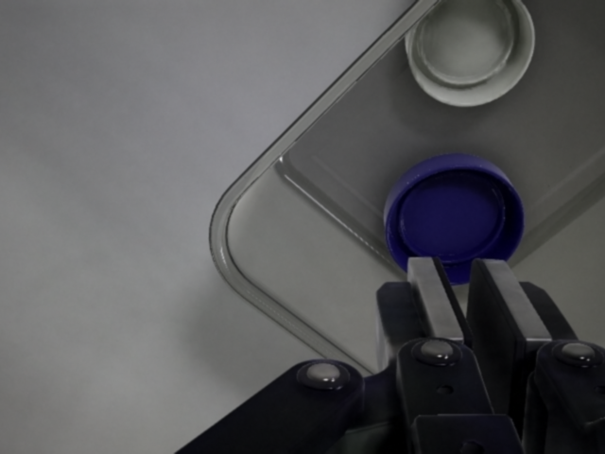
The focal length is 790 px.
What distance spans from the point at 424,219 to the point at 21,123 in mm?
122

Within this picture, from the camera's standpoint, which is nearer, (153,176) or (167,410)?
(153,176)

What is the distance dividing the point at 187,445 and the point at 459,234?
0.158 metres

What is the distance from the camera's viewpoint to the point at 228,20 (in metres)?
0.213

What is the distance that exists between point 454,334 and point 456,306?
1.0cm

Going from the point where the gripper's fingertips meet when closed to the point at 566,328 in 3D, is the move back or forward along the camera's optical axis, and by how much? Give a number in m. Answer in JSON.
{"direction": "back", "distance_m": 0.027}

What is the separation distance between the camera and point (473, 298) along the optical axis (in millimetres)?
161

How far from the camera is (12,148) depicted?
0.232 metres

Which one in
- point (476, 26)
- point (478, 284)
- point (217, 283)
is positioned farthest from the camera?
point (217, 283)

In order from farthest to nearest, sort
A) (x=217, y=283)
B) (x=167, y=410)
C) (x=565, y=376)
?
(x=167, y=410) > (x=217, y=283) > (x=565, y=376)

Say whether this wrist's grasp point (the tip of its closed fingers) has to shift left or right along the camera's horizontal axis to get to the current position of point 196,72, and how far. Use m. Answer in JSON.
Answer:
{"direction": "left", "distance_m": 0.061}

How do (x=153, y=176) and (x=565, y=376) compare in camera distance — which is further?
(x=153, y=176)

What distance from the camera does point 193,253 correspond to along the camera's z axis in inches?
9.90

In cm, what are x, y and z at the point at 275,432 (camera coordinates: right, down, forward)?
(-0.4, 2.7, 10.4)

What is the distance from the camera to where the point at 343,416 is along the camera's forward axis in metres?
0.111

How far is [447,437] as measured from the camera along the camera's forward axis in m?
0.093

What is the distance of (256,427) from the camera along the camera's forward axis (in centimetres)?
10.5

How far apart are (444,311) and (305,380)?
1.37 inches

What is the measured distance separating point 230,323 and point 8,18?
117 mm

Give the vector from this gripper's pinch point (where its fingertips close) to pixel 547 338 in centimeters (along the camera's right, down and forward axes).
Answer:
(0.9, 0.2, -3.8)

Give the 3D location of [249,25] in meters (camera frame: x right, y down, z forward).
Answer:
(-0.014, -0.055, 0.214)

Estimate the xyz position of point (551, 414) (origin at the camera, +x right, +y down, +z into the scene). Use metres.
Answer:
(0.037, 0.028, 0.116)

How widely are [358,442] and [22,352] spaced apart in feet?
0.623

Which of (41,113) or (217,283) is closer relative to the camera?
(41,113)

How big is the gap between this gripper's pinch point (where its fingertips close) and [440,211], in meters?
0.076

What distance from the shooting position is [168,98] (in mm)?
225

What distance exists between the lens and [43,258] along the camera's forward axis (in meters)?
0.252
